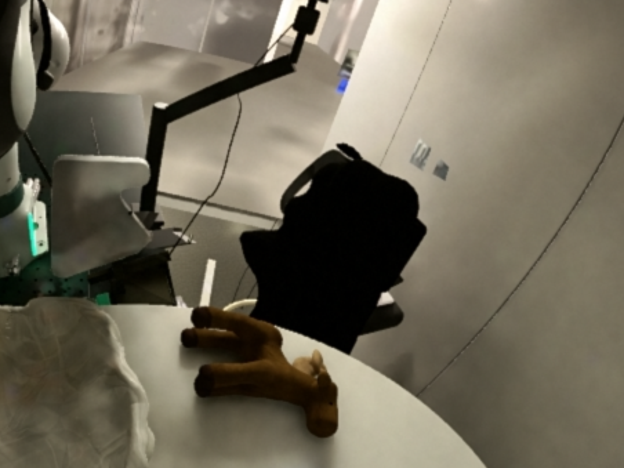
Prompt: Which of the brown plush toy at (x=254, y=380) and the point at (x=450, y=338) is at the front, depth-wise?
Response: the brown plush toy at (x=254, y=380)

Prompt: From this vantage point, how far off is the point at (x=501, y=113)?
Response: 96.4 centimetres

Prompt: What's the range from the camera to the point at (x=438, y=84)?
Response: 132.3 centimetres

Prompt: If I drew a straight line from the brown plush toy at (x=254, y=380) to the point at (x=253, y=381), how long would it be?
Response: 0.3 centimetres

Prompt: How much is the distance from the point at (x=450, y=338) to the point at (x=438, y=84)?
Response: 93.6 centimetres

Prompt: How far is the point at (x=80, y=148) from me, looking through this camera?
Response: 81.8 centimetres

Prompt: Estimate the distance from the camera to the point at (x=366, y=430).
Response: 44.5 centimetres

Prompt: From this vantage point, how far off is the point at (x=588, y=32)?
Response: 64.9 centimetres

